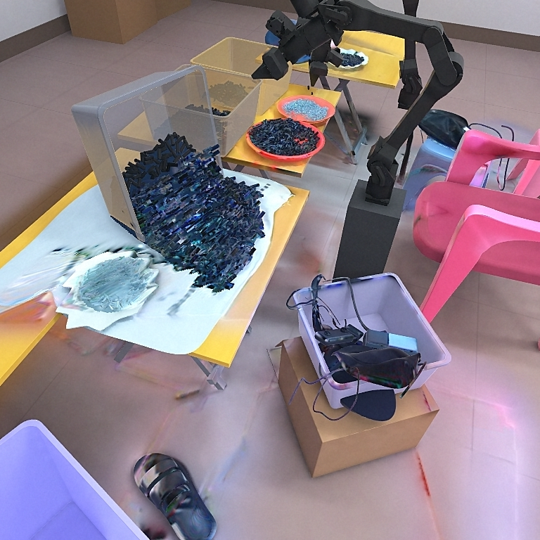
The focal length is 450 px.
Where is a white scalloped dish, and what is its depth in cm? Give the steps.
Location: (77, 313)
Edges: (58, 312), (148, 268)
Apparent span = √((148 − 58)² + (312 − 268)²) = 100 px
Actual span ≈ 20.0 cm
Depth = focal length × actual span ÷ apparent span = 450 × 20.0 ÷ 100 = 90.0 cm
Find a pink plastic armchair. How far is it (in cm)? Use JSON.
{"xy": [455, 235], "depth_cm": 126.5}
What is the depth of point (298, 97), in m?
1.613
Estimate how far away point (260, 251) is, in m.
1.058
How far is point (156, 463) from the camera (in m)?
1.157
